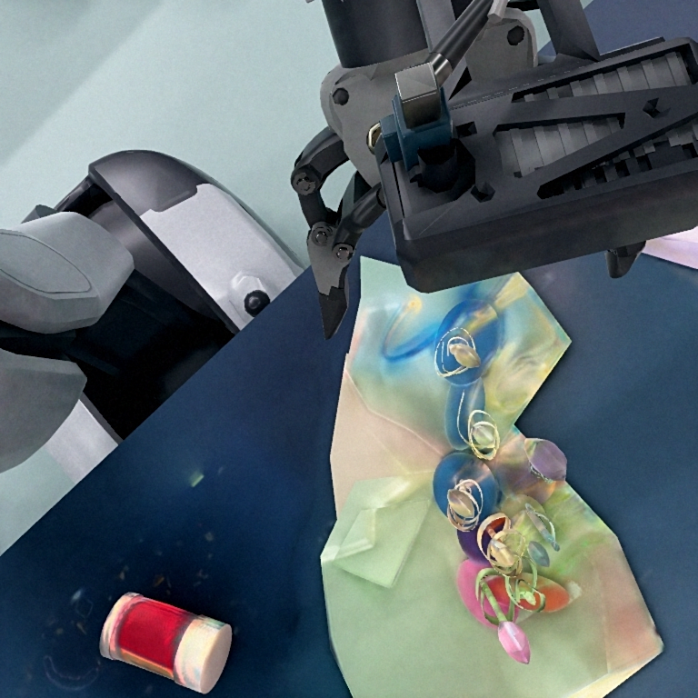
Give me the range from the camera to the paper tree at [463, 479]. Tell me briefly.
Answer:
Seen from the camera, the paper tree at [463, 479] lies at a depth of 0.407 m.
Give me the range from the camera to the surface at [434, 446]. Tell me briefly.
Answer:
Seen from the camera, the surface at [434, 446] lies at a depth of 0.417 m.
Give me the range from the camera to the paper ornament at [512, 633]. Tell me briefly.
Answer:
Seen from the camera, the paper ornament at [512, 633] lies at a depth of 0.296 m.
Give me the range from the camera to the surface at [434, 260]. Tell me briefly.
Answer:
Seen from the camera, the surface at [434, 260] lies at a depth of 0.108 m.
